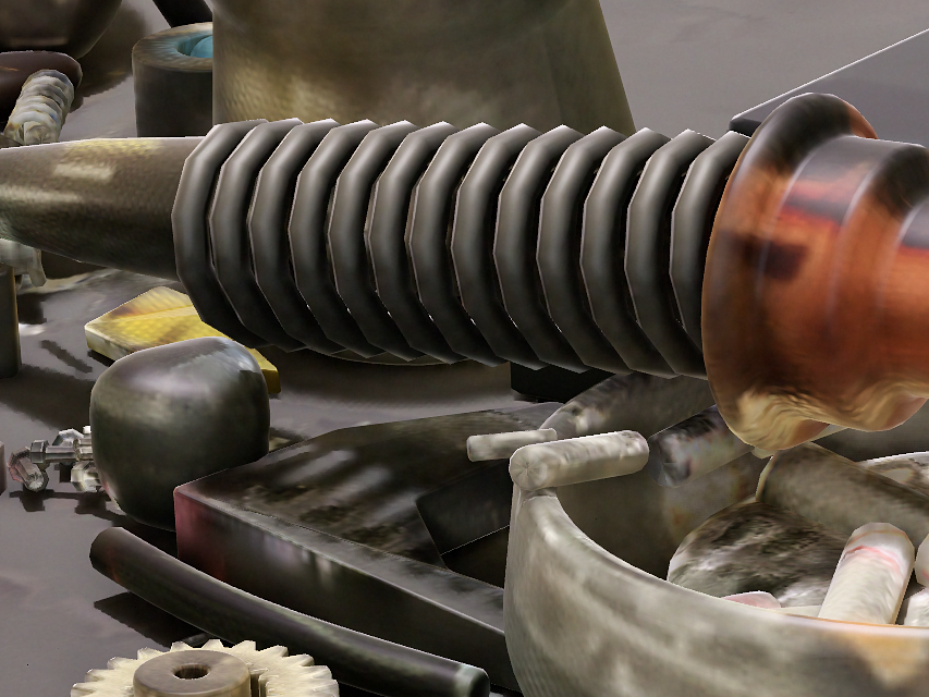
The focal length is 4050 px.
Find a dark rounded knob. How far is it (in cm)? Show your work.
Position in the image: (135, 424)
Endpoints: (101, 484), (252, 356)
Apparent size = sqrt((252 - 101)^2 + (484 - 356)^2) = 198 px
True size ≈ 2.7 cm
Distance from the camera = focal length * true size / apparent size = 4050 * 2.7 / 198 = 55.2 cm
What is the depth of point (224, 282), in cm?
52.0
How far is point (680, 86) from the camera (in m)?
0.748
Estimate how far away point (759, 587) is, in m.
0.483
